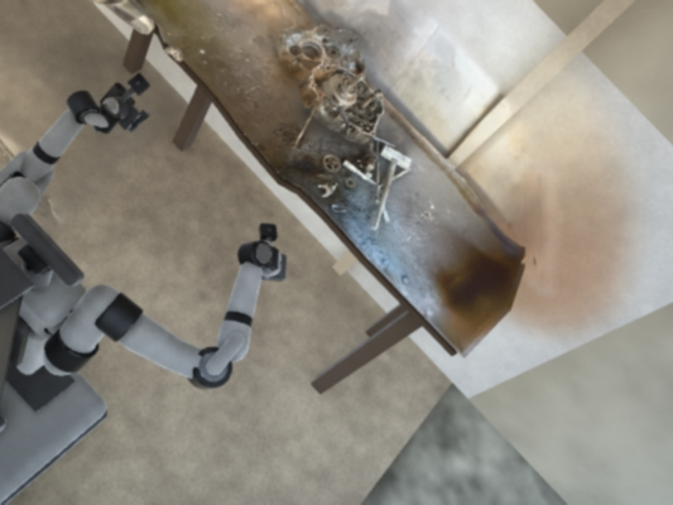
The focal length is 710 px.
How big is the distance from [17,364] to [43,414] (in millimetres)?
569

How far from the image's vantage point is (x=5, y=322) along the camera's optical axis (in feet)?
4.60

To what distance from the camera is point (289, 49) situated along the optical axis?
2.34 meters

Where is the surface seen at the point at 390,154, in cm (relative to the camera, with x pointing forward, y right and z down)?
(233.6, 17.8, -32.2)

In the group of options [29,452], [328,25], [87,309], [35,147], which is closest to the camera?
[87,309]

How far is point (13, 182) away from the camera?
1.53m

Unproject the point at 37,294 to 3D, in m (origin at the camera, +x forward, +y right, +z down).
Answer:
(1.483, -0.624, 0.088)

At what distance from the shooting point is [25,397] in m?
2.19

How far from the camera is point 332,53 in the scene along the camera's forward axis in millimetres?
2402

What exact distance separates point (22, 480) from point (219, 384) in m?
0.99

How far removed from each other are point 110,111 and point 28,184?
309 mm

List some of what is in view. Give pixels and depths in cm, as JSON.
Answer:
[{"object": "hammer", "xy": [388, 152], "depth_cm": 233.3}]

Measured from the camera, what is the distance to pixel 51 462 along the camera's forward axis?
2.24 m

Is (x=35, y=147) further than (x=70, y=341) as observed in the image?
Yes

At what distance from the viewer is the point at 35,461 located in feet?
7.02

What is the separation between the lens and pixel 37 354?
1.66 m

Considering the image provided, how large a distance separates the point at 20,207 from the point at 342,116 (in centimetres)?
102.4

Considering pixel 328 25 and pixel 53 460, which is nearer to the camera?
pixel 53 460
